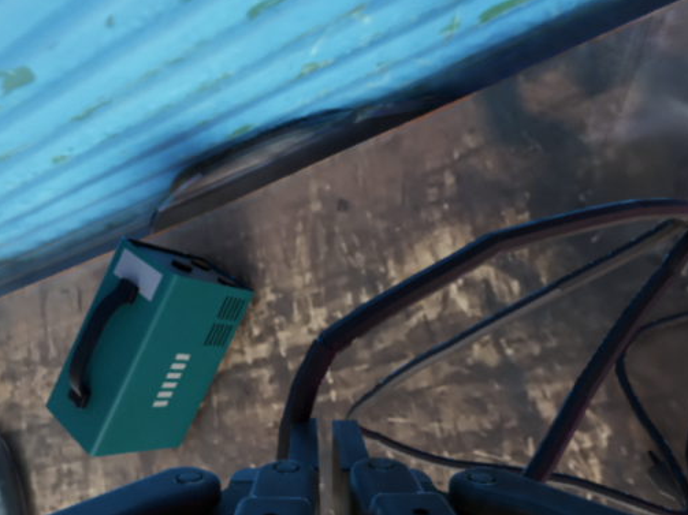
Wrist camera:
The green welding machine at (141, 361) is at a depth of 0.64 m.
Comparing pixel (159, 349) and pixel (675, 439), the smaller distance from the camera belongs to pixel (675, 439).
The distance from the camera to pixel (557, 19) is 0.69 m.
